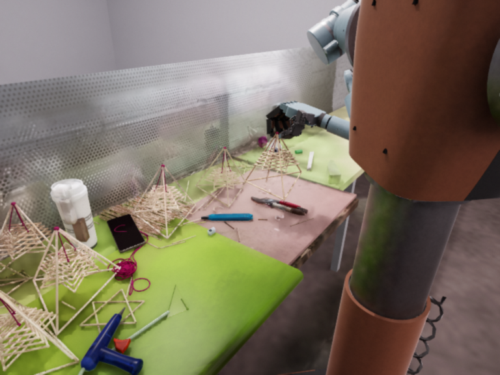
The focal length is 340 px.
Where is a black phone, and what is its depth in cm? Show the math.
Pixel: (123, 242)
Edges: (113, 237), (137, 227)
Size in the image = √((137 − 113)² + (237 − 227)²) = 26 px
Physical size ≈ 7.0 cm
Distance from the camera = focal length × physical size ÷ size in the image = 340 × 7.0 ÷ 26 = 91.5 cm
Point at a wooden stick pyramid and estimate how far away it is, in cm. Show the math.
Pixel: (283, 156)
Edges: (263, 190), (289, 150)
Size in the image = √((289 − 263)² + (190 − 150)²) = 48 px
Physical size ≈ 14.6 cm
Distance from the camera = focal length × physical size ÷ size in the image = 340 × 14.6 ÷ 48 = 103.4 cm
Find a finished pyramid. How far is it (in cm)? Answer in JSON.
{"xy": [35, 329], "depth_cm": 60.9}
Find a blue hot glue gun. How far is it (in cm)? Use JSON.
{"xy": [105, 353], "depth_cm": 61.7}
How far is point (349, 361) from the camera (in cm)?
67.7
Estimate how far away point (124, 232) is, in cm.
97.1
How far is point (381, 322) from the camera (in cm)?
59.7
